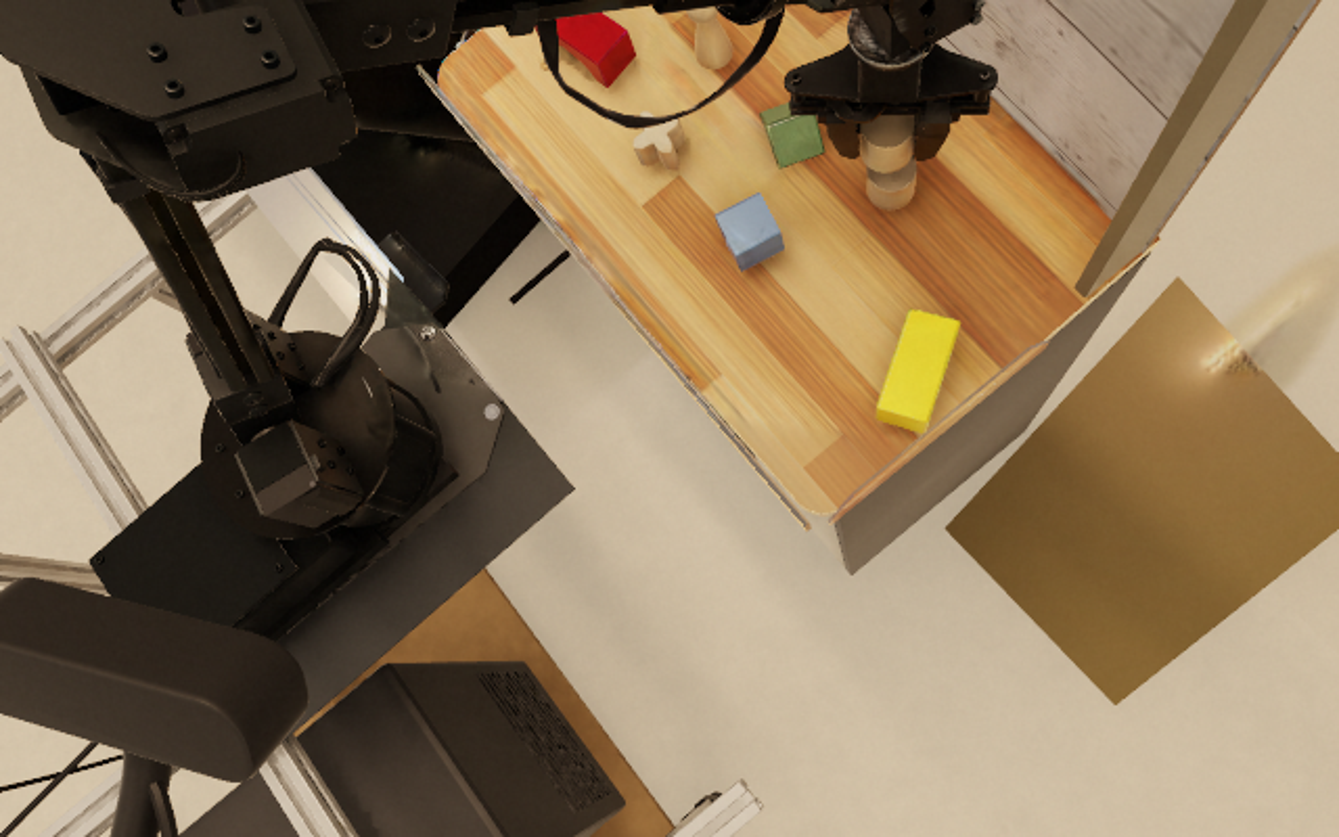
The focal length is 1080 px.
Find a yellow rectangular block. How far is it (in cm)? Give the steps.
Position in the image: (919, 386)
Opposite edges: (898, 426), (935, 314)
Size in pixels = √((935 − 898)² + (426 − 314)²) = 118 px
True size ≈ 6.5 cm
Distance = focal length × true size / size in pixels = 1080 × 6.5 / 118 = 59.5 cm
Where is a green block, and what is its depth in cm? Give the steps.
Position in the image: (787, 143)
Opposite edges: (783, 104), (803, 160)
Size in pixels = √((803 − 783)² + (160 − 104)²) = 59 px
True size ≈ 3.7 cm
Distance = focal length × true size / size in pixels = 1080 × 3.7 / 59 = 67.7 cm
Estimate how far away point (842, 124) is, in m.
0.556
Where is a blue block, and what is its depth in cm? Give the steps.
Position in the image: (752, 214)
Opposite edges: (736, 203), (764, 259)
Size in pixels = √((764 − 736)² + (259 − 203)²) = 63 px
True size ≈ 3.7 cm
Distance = focal length × true size / size in pixels = 1080 × 3.7 / 63 = 63.4 cm
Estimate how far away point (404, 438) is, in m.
0.586
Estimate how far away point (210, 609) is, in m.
0.582
